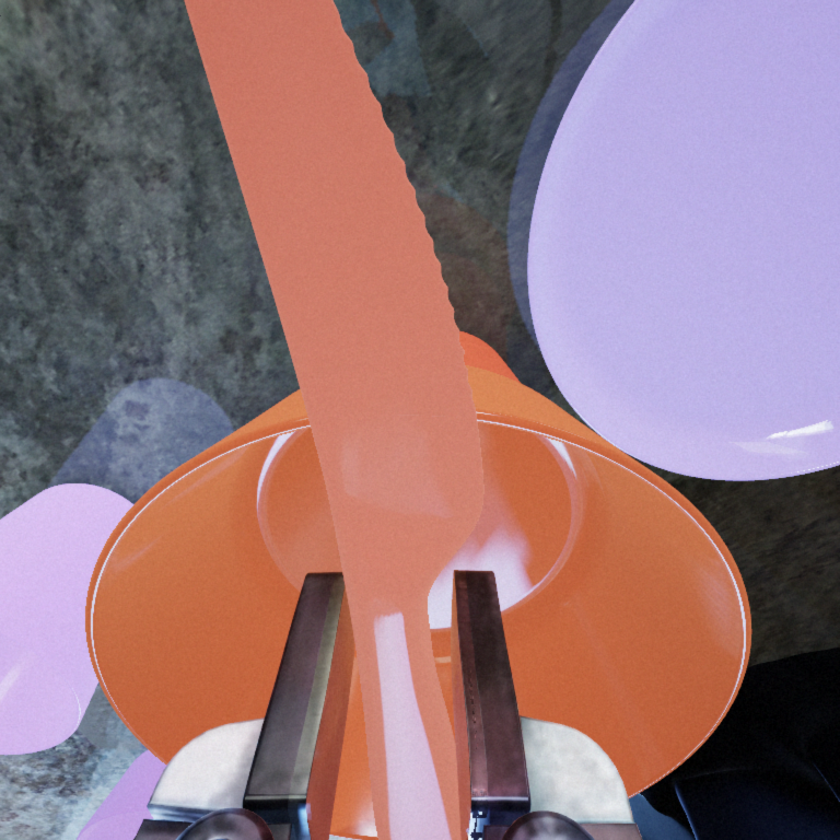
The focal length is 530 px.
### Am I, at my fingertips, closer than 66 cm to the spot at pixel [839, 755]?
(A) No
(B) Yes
(B) Yes

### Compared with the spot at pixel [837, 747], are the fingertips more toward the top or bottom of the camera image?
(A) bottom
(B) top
(B) top

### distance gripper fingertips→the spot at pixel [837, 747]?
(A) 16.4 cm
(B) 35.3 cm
(B) 35.3 cm

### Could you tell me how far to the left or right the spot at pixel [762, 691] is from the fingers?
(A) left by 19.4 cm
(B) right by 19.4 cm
(B) right by 19.4 cm

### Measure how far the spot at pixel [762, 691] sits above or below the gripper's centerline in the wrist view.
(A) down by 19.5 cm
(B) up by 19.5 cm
(A) down by 19.5 cm

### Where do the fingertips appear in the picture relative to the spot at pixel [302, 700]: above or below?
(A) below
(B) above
(B) above

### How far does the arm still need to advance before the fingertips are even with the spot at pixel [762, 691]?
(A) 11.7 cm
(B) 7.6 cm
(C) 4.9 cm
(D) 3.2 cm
(A) 11.7 cm

